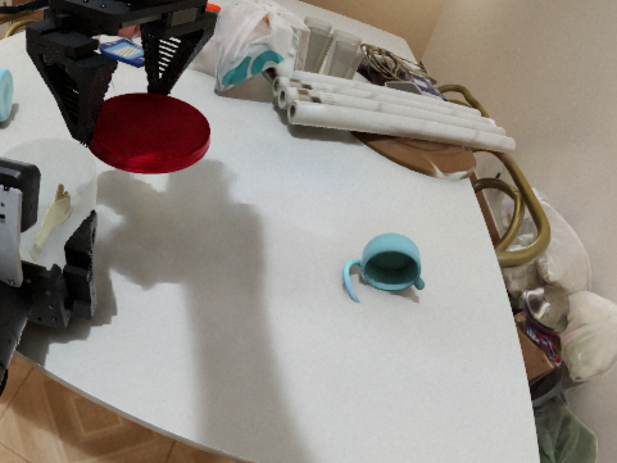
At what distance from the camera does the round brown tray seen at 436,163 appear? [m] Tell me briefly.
Approximately 0.649 m.
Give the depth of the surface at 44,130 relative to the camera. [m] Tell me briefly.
Close to 0.405 m.
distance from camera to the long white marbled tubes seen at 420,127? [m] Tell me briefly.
0.658 m from the camera.
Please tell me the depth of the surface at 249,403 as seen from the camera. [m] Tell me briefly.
It's 0.272 m away.
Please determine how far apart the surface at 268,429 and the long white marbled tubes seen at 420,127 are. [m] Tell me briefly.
Best guess: 0.568 m.
